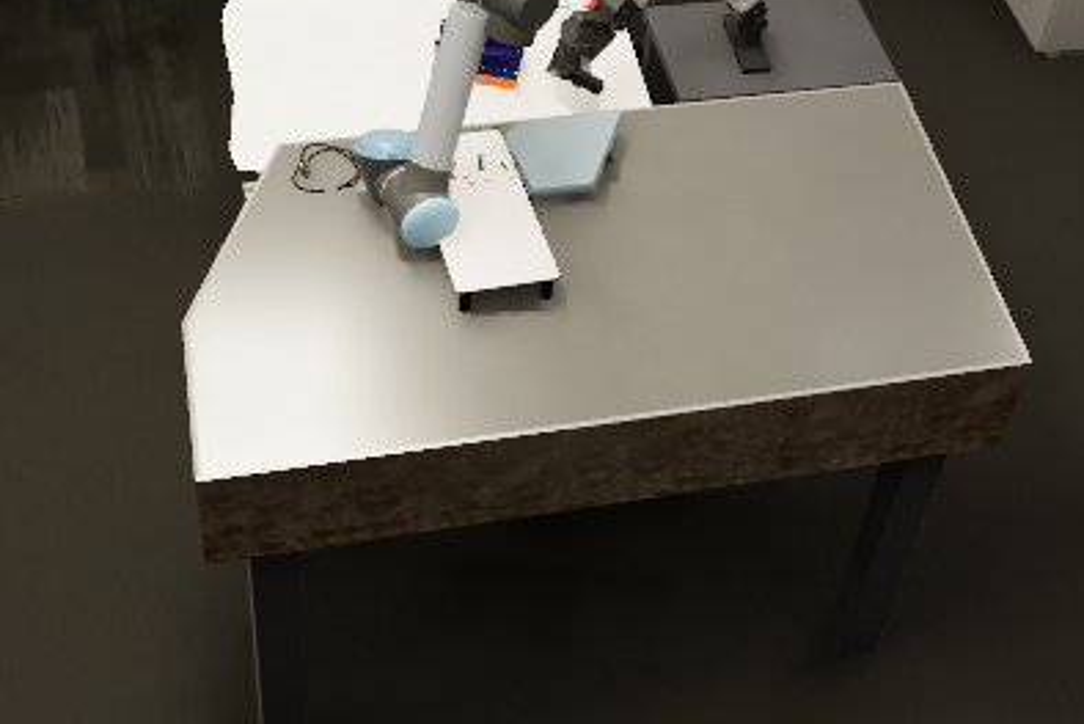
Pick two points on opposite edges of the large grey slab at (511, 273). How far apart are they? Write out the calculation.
Actual size ≈ 151.0 cm
Edges: (184, 320), (959, 210)
Apparent size = √((959 - 184)² + (320 - 210)²) = 783 px
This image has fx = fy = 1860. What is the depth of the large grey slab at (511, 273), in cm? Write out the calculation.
Depth = focal length · actual size / apparent size = 1860 · 151.0 / 783 = 358.7 cm
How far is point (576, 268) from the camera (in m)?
3.509
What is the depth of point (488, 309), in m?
3.411
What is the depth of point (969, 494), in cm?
461.8
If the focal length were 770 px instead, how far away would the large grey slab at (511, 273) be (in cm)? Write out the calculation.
Depth = focal length · actual size / apparent size = 770 · 151.0 / 783 = 148.5 cm
